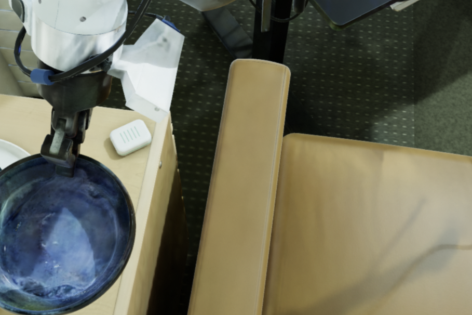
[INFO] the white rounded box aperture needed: 57 millimeters.
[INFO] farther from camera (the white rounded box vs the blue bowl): The white rounded box.
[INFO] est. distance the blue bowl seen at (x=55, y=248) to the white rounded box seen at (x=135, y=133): 274 millimeters.
